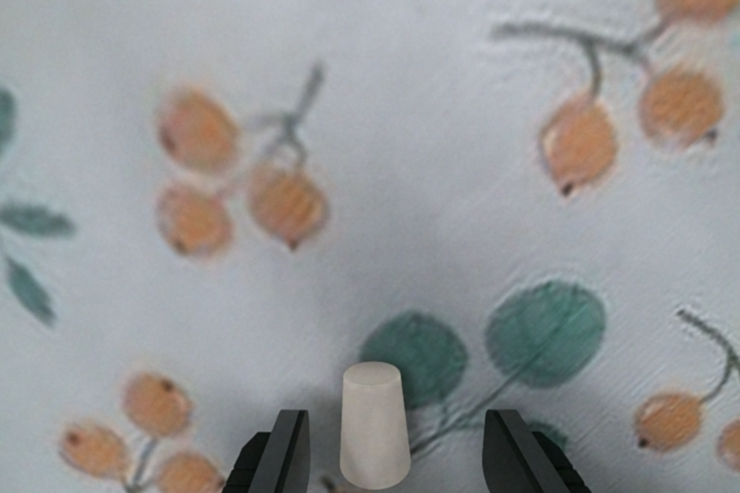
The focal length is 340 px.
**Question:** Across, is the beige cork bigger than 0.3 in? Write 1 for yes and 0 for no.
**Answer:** 1

